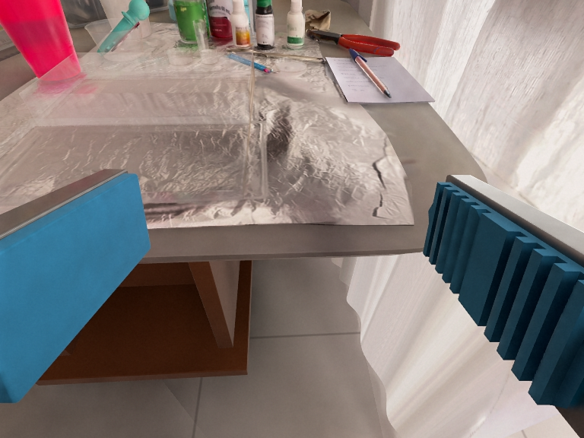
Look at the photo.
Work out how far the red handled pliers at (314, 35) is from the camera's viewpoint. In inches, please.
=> Around 18.6 inches.
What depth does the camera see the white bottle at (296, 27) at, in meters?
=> It's about 0.440 meters away.
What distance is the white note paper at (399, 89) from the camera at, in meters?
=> That's 0.354 meters.
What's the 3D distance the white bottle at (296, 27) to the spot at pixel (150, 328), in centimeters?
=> Looks like 85.2 centimeters.
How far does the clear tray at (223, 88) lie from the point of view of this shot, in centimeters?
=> Its depth is about 34.8 centimeters.
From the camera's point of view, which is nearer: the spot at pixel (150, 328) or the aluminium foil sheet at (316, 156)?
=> The aluminium foil sheet at (316, 156), I think.
